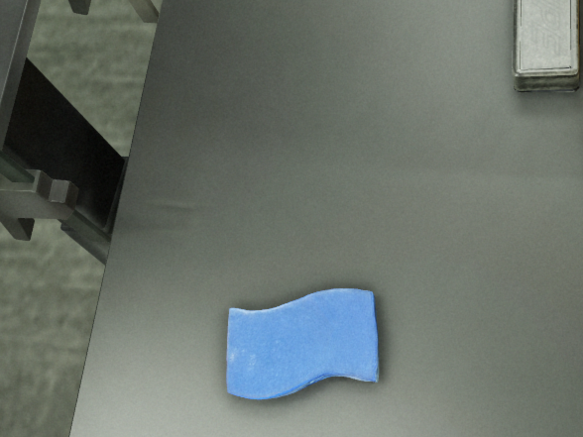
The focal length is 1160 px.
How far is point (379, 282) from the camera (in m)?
0.89
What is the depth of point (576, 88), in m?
0.91
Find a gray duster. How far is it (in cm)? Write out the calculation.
Pixel: (544, 27)
Opposite edges: (512, 15), (580, 15)
Size in pixels = 580 − 512 = 68 px
Real size ≈ 5.2 cm
Distance = focal length × real size ÷ size in pixels = 1160 × 5.2 ÷ 68 = 88.7 cm
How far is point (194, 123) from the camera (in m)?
0.98
